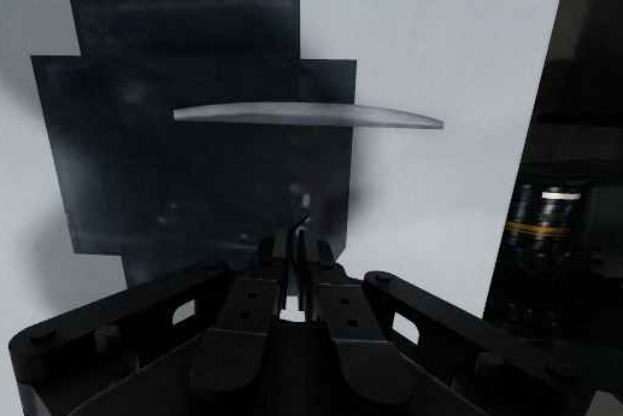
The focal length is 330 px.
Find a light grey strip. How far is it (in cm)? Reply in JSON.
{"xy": [370, 118], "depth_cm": 15.8}
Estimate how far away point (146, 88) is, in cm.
16.3
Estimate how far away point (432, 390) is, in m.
0.07
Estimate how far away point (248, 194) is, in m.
0.17
